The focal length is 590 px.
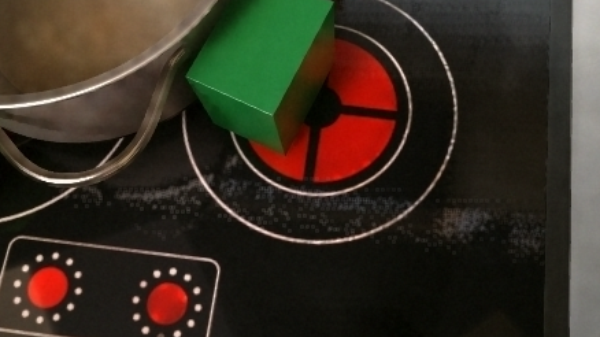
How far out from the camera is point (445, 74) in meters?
0.20

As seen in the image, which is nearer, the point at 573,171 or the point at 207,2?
the point at 207,2

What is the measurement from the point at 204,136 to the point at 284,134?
0.03m

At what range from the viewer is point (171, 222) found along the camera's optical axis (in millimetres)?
188

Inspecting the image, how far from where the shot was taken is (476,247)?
179mm

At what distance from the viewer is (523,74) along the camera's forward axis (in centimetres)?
19.3

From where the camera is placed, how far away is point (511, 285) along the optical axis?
0.577 feet

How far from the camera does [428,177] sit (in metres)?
0.19

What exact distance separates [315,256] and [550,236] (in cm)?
7.3

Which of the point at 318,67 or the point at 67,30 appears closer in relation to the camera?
the point at 318,67

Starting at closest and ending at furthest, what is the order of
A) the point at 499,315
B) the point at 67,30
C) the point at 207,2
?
the point at 207,2 → the point at 499,315 → the point at 67,30

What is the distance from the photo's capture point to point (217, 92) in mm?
158

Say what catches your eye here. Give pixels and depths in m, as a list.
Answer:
- green block (251, 88): 0.157 m

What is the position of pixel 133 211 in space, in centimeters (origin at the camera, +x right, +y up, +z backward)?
(-5.2, -1.4, -18.9)

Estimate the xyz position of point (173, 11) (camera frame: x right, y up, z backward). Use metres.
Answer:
(-0.044, 0.055, -0.206)

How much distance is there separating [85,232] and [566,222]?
0.15 meters

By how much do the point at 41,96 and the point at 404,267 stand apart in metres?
0.11

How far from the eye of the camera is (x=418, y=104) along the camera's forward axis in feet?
0.63
